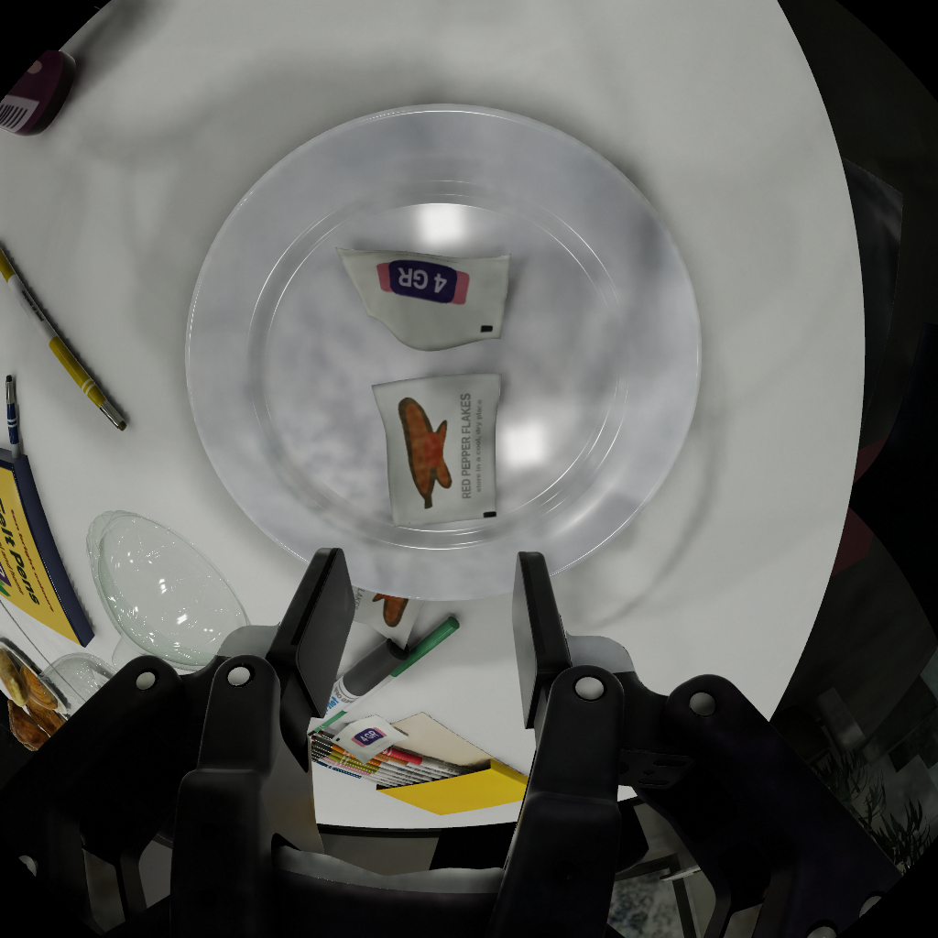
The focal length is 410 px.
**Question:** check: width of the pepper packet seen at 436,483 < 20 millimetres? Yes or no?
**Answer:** no

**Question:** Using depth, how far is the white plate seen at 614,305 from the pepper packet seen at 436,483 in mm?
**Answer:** 90 millimetres

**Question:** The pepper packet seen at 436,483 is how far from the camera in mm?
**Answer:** 152 millimetres

